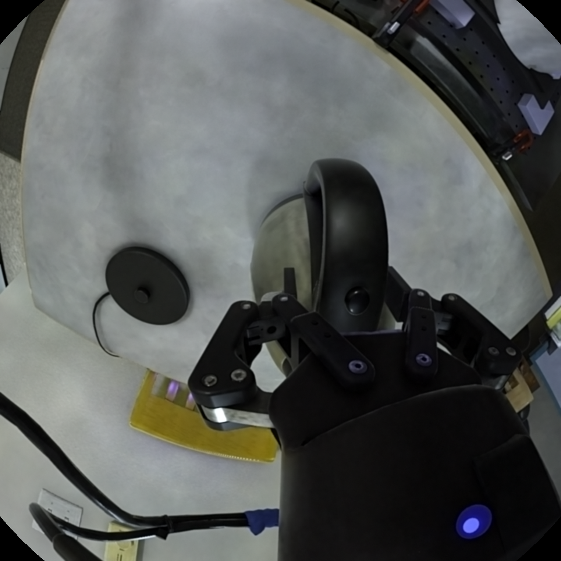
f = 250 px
[request] What distance is point <182, 429> from the camera at? In m, please. A rough figure will do. Answer in JSON.
[reply] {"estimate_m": 0.55}
[request] Point <496, 155> and point <475, 221>: which is further from the camera? Answer in JSON.
[reply] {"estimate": "point <475, 221>"}
[request] Is distance camera to point <381, 283> smaller than 0.072m? Answer in JSON.
[reply] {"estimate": false}
